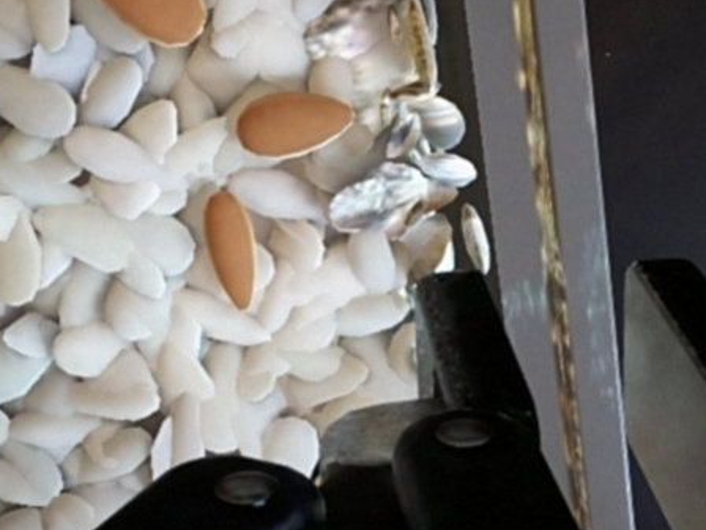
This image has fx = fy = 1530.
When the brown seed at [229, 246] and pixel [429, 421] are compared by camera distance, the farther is the brown seed at [229, 246].
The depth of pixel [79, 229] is 209 mm.
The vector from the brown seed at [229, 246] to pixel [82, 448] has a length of 42 mm.
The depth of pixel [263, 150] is 202 mm.
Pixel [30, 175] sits 208 mm from the camera.
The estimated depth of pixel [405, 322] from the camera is 219 mm.
